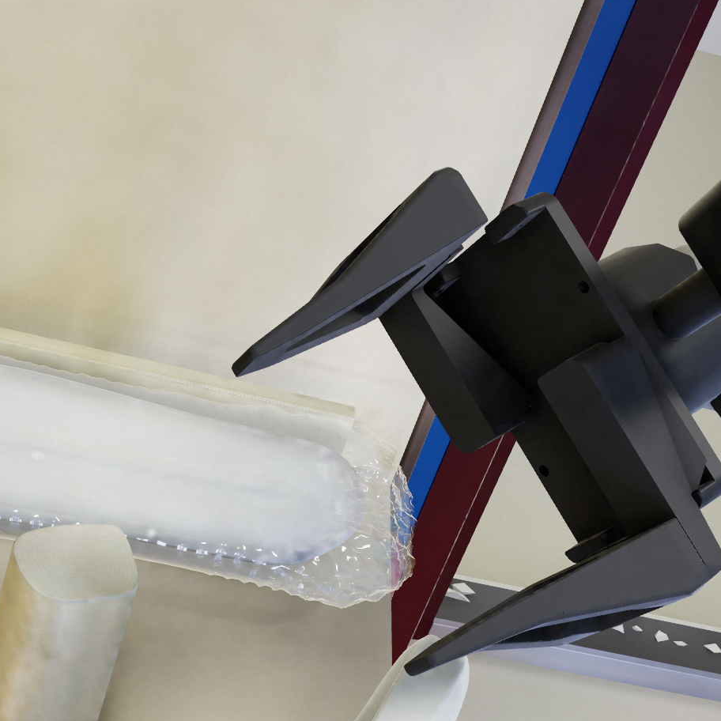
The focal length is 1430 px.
farther one between the surface at [646, 393] and the small rounded block at [61, 602] ... the small rounded block at [61, 602]
farther one between the surface at [350, 235] and the surface at [632, 661] ... the surface at [632, 661]
farther one between the surface at [415, 167] and the surface at [50, 594] ... the surface at [415, 167]
farther one between the surface at [340, 278] and the surface at [597, 651] ... the surface at [597, 651]
Euclidean the surface at [50, 594]–the surface at [350, 235] ... 0.27 metres
Euclidean the small rounded block at [61, 602]–the surface at [632, 661] ... 1.45 metres
